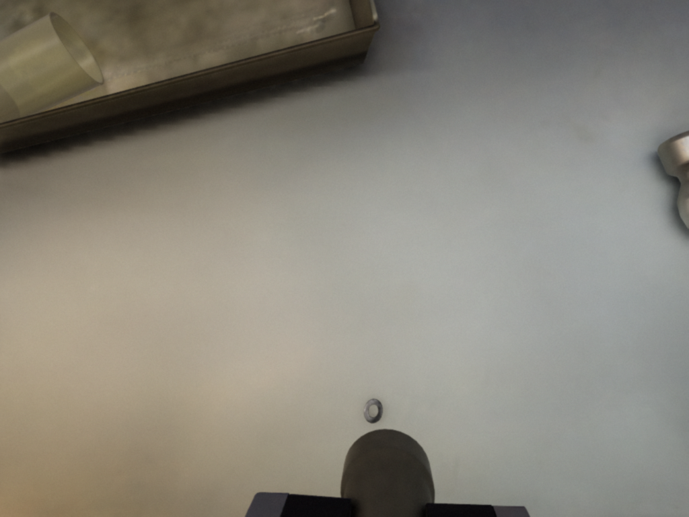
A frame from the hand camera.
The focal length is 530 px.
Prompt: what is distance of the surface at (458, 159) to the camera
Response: 36.7 cm

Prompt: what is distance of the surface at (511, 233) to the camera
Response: 35.3 cm

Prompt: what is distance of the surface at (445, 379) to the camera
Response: 33.8 cm

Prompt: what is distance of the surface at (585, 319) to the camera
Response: 33.7 cm

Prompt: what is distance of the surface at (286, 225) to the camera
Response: 37.0 cm

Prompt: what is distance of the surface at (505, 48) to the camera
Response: 38.1 cm

